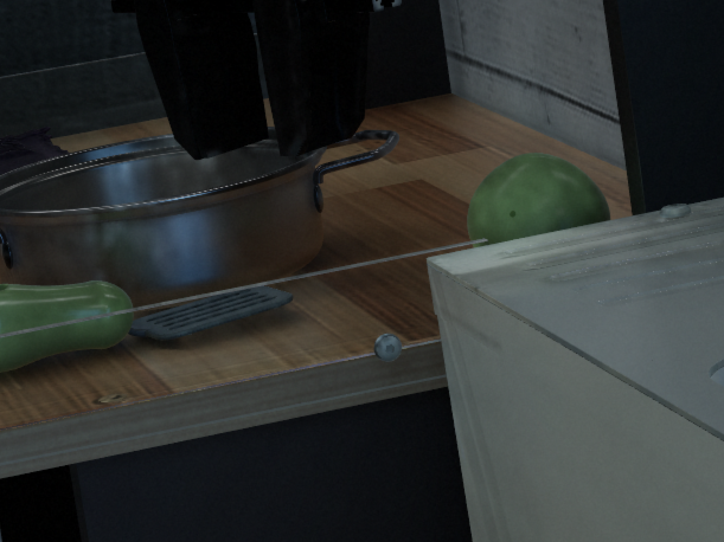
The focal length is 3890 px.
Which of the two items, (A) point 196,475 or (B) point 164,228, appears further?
(B) point 164,228

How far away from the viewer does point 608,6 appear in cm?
94.3

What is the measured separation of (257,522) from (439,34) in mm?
366

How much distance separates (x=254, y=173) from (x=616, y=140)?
10.7 cm

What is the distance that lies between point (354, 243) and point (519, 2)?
0.482 ft

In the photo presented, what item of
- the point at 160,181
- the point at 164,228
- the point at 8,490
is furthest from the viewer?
the point at 8,490

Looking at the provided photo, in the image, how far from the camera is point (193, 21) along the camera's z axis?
3.327 ft

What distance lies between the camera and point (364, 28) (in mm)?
994

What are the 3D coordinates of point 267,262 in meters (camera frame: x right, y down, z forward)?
(-0.025, -0.002, 1.018)

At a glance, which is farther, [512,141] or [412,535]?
[512,141]

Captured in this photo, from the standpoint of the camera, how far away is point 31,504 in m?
1.27

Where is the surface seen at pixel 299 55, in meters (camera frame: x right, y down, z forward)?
(-0.016, -0.054, 0.979)

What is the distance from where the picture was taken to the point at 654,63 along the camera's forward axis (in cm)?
94.1

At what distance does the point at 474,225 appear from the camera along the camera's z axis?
96.9 centimetres

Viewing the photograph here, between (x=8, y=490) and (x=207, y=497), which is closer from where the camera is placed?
(x=207, y=497)

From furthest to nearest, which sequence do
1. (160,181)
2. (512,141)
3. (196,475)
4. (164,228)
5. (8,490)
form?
(8,490)
(512,141)
(160,181)
(164,228)
(196,475)

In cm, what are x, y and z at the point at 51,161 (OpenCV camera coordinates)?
(-8.6, -3.1, 108.3)

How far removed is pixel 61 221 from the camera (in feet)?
3.30

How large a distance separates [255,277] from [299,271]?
2.3cm

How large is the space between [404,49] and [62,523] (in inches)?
7.56

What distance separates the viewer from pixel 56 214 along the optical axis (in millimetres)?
1004

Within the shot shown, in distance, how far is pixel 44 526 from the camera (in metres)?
1.28
